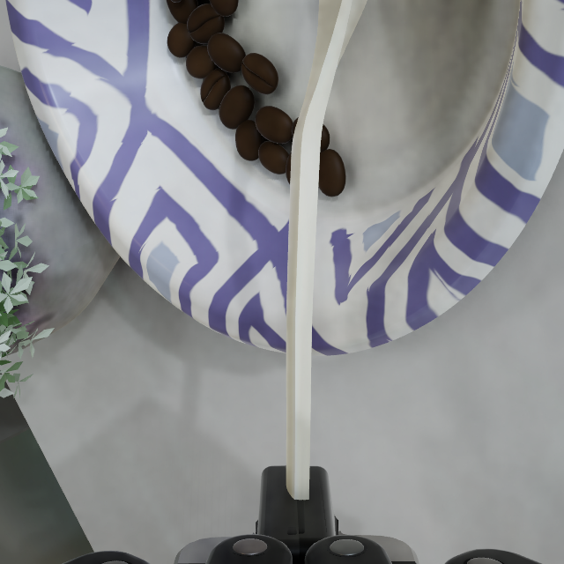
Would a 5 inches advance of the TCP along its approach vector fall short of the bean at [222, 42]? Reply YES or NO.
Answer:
NO
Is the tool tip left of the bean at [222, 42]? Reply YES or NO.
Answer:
NO
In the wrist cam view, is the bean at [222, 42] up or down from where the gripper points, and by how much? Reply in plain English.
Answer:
Nudge it 4 inches up.
